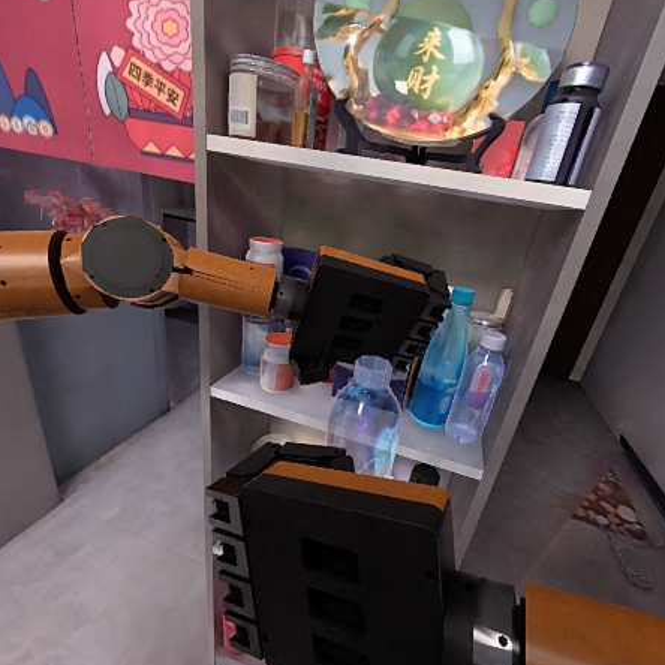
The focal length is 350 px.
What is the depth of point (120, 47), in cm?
61.7
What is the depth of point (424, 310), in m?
0.365
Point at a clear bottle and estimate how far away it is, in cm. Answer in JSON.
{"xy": [478, 366], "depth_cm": 48.6}
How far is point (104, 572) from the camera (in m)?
1.079
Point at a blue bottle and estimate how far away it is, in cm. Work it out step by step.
Pixel: (451, 352)
Opposite edges: (425, 426), (459, 305)
Size in pixels = sqrt((459 - 425)^2 + (426 - 305)^2) = 126 px
Actual size ≈ 19.8 cm
Depth = focal length * actual size / size in pixels = 350 * 19.8 / 126 = 55.0 cm
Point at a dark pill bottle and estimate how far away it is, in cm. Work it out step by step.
Pixel: (574, 104)
Opposite edges: (540, 128), (588, 143)
Size in pixels = sqrt((588 - 540)^2 + (143 - 128)^2) = 50 px
Actual size ≈ 5.0 cm
Depth = focal length * actual size / size in pixels = 350 * 5.0 / 50 = 35.0 cm
